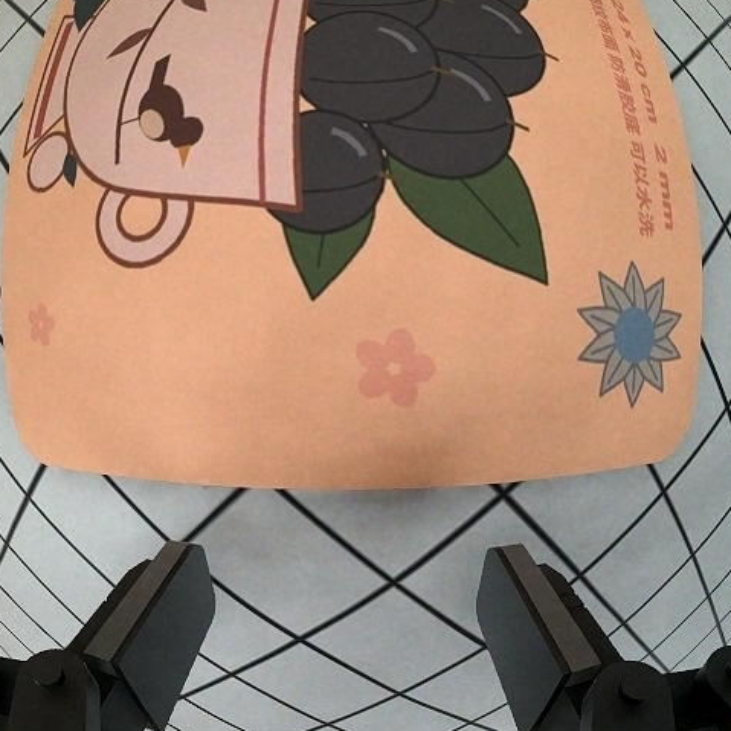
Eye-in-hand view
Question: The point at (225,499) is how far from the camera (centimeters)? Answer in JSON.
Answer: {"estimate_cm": 8.8}

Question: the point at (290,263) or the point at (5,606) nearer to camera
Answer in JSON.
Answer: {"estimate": "point at (290,263)"}

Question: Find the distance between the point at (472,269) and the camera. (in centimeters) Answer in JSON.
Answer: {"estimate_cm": 7.9}

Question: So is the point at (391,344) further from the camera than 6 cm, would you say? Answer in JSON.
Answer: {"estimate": true}

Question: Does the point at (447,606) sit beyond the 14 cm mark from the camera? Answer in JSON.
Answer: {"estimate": false}

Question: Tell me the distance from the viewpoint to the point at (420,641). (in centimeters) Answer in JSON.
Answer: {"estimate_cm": 9.8}

